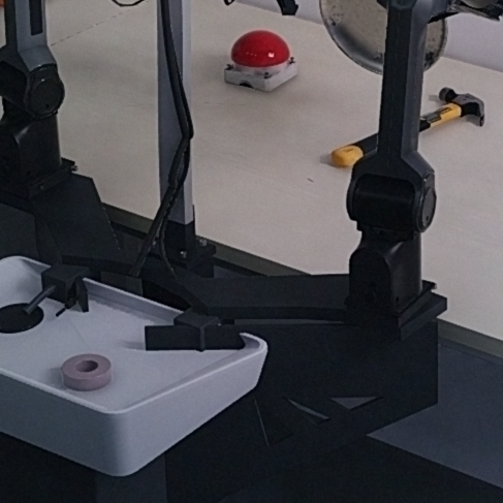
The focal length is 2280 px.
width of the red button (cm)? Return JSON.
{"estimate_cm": 11}
